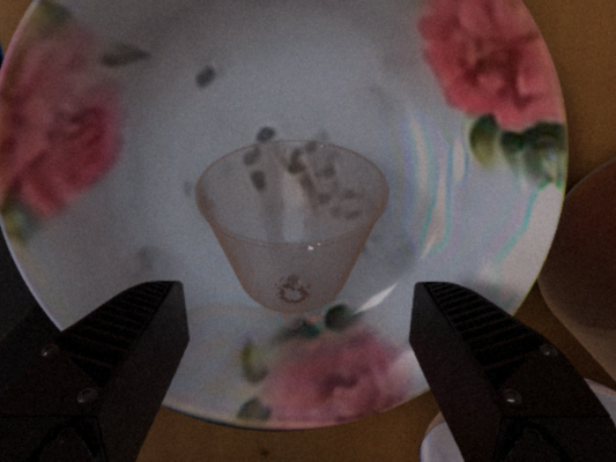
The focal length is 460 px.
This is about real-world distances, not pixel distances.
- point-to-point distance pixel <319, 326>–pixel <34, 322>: 409 millimeters
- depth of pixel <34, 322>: 487 millimeters
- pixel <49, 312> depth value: 175 millimeters
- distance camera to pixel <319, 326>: 216 millimeters
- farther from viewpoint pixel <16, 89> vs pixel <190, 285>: Pixel <190, 285>
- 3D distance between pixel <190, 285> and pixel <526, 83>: 157 millimeters
